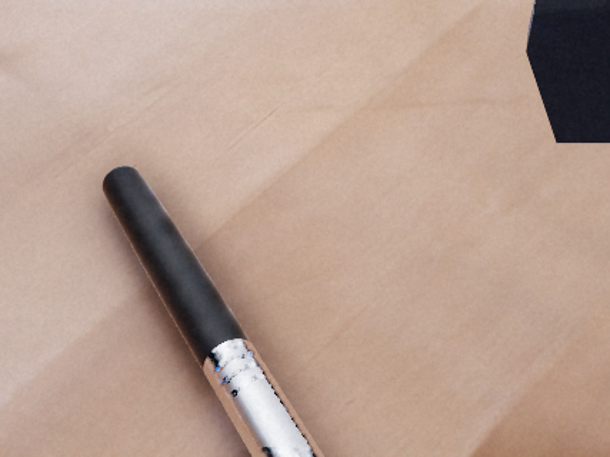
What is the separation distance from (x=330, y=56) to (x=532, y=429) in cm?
14.1

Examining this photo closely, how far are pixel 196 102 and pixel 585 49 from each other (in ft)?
0.730

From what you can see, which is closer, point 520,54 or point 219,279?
point 219,279

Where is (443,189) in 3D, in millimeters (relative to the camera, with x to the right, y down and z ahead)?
(36, -10, 447)

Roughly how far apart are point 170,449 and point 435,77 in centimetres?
14.6

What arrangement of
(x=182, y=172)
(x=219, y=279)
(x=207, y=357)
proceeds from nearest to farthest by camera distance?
(x=207, y=357) → (x=219, y=279) → (x=182, y=172)

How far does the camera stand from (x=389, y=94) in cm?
47.3

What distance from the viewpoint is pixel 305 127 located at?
46.4 cm

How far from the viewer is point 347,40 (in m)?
0.490

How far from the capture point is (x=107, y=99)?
473mm

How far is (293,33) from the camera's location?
49.3cm

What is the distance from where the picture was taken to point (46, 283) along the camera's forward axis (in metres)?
0.424

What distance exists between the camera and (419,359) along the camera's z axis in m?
0.406

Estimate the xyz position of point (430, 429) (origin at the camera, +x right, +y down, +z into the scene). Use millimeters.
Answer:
(29, 46, 391)

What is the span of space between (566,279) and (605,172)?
4.1 centimetres

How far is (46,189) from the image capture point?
1.468ft
